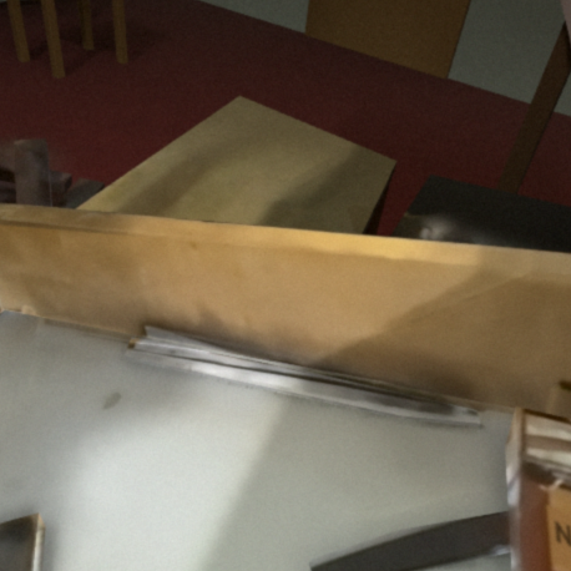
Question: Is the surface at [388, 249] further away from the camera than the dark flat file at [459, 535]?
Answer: yes

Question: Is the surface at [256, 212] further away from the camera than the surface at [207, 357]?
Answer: yes

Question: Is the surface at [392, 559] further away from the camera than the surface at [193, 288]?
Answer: no

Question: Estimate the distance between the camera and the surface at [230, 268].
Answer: 21.6 centimeters

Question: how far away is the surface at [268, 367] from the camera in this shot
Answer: 23.8 centimeters

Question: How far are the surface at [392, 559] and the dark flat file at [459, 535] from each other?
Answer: 2.3 centimeters

